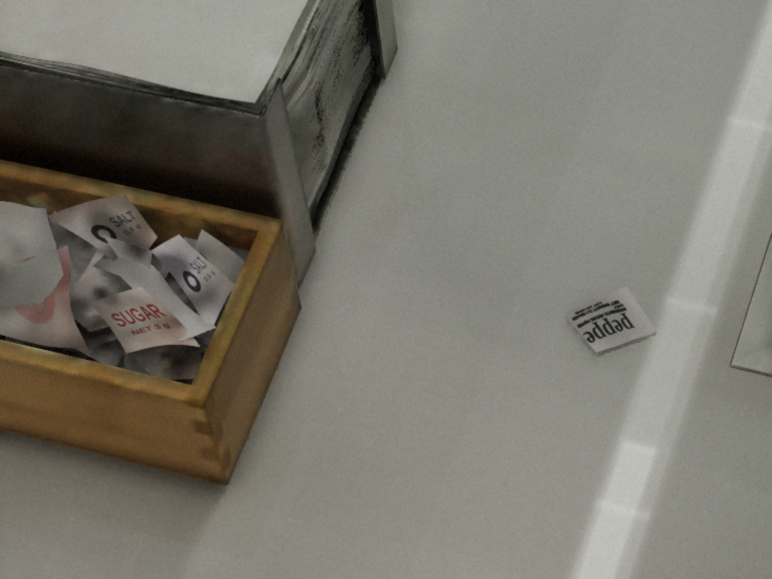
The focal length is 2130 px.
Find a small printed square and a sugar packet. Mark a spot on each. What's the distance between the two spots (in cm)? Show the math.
Small printed square: pixel (620, 316), depth ≈ 86.7 cm
Sugar packet: pixel (154, 325), depth ≈ 81.9 cm
Offset across the image ≈ 18.5 cm
Depth offset = 86.7 - 81.9 = 4.8 cm
Distance = sqrt(offset across the image^2 + depth offset^2) = sqrt(18.5^2 + 4.8^2) = 19.1 cm
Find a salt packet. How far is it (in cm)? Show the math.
Position in the image: (189, 264)
Opposite edges: (182, 288), (213, 265)
Apparent size = sqrt((213 - 182)^2 + (288 - 265)^2) = 39 px
Physical size ≈ 1.6 cm
Distance = focal length * physical size / apparent size = 2130 * 1.6 / 39 = 87.4 cm
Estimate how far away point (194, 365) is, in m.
0.830
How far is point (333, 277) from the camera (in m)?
0.896
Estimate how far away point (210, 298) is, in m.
0.822
